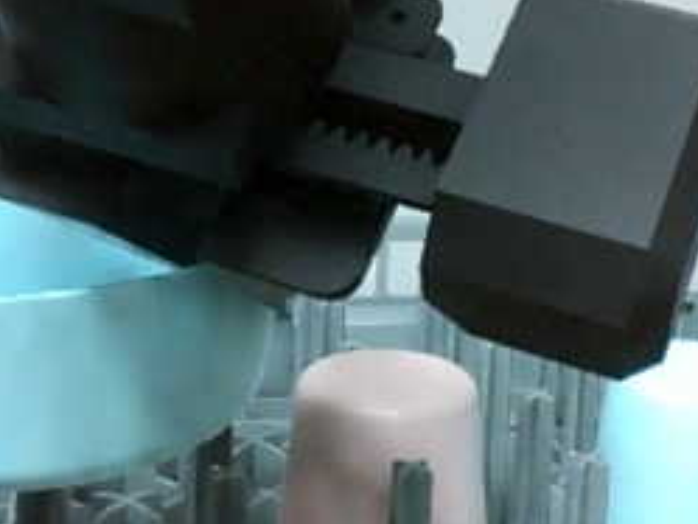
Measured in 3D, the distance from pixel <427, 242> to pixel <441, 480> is 23.7 cm.
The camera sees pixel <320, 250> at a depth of 25.5 cm.
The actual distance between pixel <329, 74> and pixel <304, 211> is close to 2.9 cm.
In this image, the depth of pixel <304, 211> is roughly 26.0 cm.
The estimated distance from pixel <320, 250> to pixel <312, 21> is 4.5 cm.
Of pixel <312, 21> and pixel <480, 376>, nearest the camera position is pixel <312, 21>.
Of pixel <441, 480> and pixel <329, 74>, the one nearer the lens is pixel <329, 74>.
